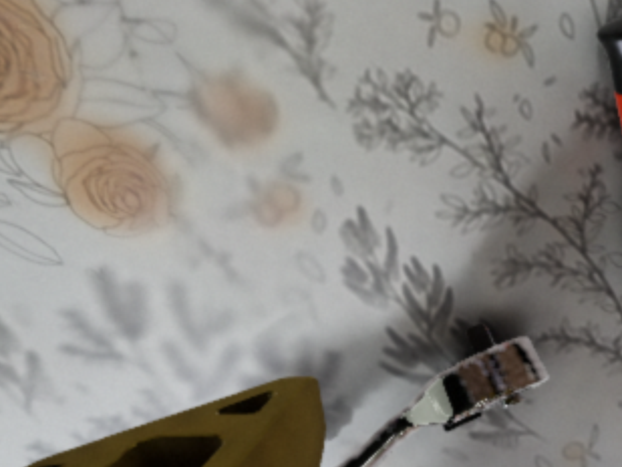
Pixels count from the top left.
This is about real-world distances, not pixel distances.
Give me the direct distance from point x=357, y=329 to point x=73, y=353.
0.082 metres

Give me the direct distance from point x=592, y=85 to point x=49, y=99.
0.136 metres

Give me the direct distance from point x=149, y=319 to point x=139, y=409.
0.035 metres

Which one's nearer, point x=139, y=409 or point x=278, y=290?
Point x=278, y=290

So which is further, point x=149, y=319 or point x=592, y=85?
Point x=149, y=319

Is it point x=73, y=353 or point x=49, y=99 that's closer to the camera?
Point x=49, y=99

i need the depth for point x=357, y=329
0.173 metres

